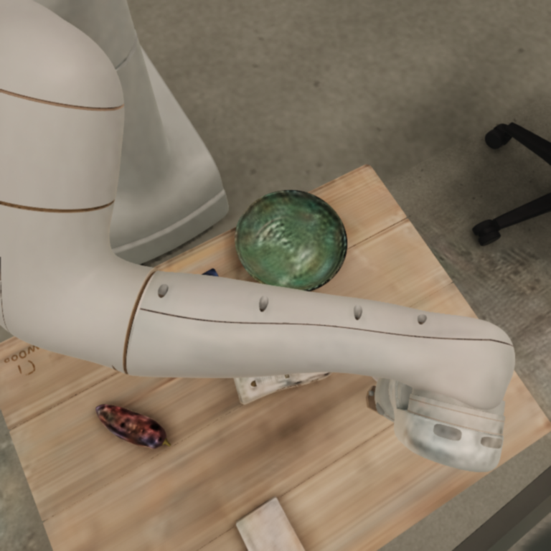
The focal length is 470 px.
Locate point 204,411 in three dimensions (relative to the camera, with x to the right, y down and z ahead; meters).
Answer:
(-0.121, 0.230, 0.798)

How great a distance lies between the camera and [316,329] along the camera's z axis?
37.6cm

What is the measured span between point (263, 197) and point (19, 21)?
23.71 inches

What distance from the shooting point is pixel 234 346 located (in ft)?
1.201

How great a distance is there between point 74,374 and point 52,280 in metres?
0.525

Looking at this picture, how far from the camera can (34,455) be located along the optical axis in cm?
76.3

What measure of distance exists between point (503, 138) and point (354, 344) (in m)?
1.375

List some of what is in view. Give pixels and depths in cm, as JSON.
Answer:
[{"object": "green ceramic bowl", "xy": [272, 250], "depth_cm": 89.2}, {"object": "office chair", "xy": [483, 228], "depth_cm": 137.0}]

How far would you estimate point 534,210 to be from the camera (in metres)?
1.327

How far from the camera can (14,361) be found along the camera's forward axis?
81.0 cm

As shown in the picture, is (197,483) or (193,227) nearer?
(197,483)

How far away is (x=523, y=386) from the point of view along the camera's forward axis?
838 millimetres

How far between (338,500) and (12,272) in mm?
633

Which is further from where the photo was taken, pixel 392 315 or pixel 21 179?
pixel 392 315

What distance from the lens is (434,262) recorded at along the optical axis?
909 millimetres

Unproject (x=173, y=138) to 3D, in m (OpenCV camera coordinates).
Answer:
(-0.243, -0.325, 1.125)

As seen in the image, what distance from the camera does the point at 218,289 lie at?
38.0 cm

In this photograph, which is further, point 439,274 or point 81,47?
point 439,274
